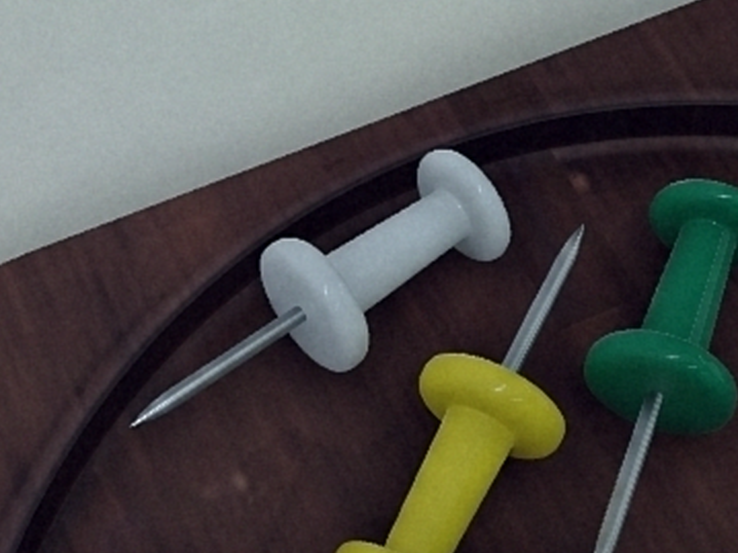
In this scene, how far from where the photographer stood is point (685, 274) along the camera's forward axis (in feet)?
0.29

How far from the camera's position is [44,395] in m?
0.08

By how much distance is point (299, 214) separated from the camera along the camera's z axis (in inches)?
3.56

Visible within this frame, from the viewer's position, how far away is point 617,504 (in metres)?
0.08

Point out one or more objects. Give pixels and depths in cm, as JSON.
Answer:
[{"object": "yellow pushpin", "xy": [517, 420], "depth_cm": 8.2}, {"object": "white pushpin", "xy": [309, 278], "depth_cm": 8.3}, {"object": "green pushpin", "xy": [685, 393], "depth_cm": 8.4}]

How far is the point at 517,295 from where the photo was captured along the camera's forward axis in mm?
93

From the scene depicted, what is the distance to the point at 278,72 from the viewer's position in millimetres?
112

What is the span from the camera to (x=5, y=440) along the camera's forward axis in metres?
0.08

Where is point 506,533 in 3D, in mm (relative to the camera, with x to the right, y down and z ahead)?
(7, 14, 86)

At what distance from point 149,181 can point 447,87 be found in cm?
2.2

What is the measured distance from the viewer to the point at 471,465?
0.268 ft

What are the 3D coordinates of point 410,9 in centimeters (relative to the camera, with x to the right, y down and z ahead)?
(0.3, -1.9, 11.5)

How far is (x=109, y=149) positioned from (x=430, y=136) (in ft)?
0.09
